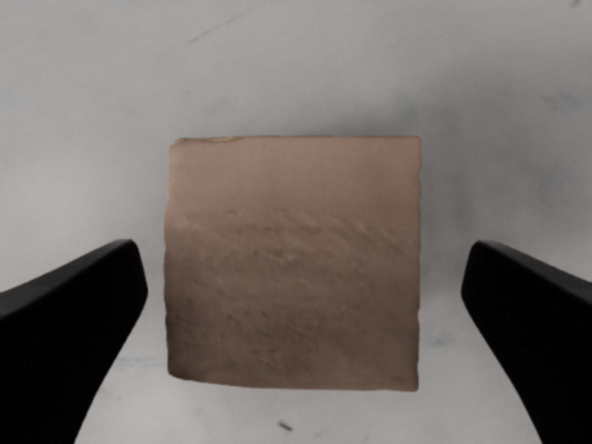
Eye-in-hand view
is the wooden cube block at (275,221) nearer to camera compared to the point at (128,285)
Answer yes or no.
Yes
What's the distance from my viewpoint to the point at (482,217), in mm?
Depth: 141mm.
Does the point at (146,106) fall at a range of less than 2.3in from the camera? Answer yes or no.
No
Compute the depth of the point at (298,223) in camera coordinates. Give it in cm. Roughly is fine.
I'd say 8cm.
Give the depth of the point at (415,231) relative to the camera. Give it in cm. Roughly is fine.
Somewhere near 8cm.
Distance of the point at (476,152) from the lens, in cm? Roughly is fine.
Roughly 14cm.
